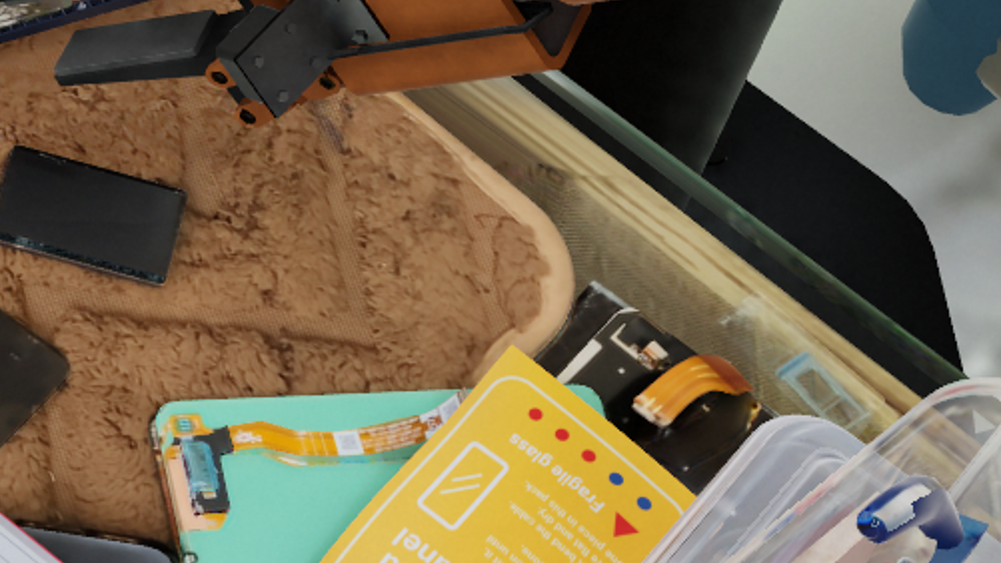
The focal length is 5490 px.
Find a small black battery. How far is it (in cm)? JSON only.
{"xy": [132, 224], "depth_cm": 199.6}
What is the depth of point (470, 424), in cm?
195.5
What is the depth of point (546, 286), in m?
2.026
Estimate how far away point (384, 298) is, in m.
2.006
